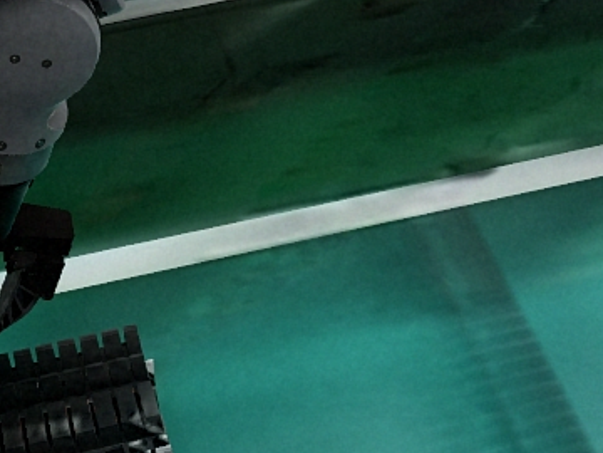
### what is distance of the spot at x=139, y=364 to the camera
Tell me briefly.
About 36.6 inches.

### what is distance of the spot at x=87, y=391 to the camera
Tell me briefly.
About 36.5 inches.

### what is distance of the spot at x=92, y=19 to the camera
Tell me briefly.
About 26.9 inches.

